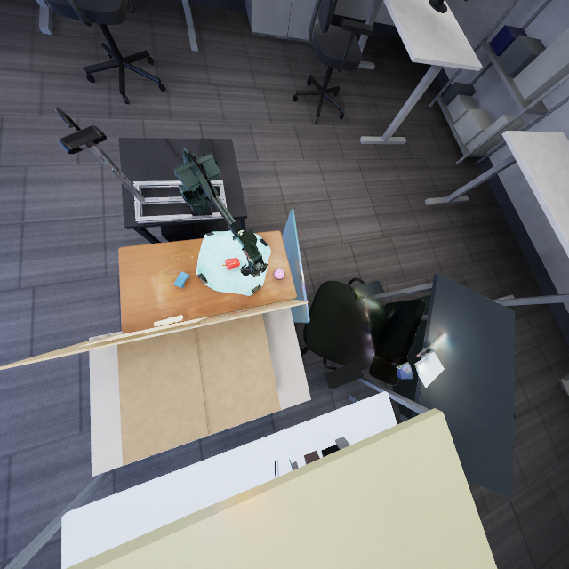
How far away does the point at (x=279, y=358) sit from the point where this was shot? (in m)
The depth is 0.811 m.
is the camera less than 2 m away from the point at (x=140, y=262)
Yes
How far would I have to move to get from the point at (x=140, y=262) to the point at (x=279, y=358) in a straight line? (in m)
That's roughly 0.728 m.
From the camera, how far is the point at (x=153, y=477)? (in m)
1.075 m from the camera.
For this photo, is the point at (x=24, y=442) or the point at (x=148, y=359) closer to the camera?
Should be the point at (x=148, y=359).
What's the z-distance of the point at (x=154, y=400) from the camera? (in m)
About 0.581 m.
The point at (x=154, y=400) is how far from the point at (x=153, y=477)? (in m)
That's roughly 1.040 m.
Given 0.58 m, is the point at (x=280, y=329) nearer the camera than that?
No
